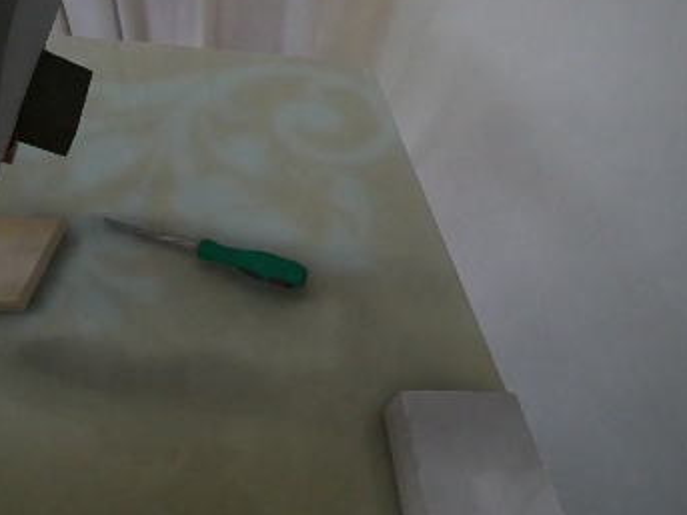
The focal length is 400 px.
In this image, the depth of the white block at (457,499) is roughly 26.3 centimeters.
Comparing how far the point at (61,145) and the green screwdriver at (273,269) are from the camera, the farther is the green screwdriver at (273,269).
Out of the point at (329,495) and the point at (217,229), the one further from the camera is the point at (217,229).
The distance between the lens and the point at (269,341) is 32.5 centimeters.
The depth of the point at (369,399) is 32.5 centimeters.
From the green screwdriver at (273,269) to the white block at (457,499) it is 19.7 centimeters.
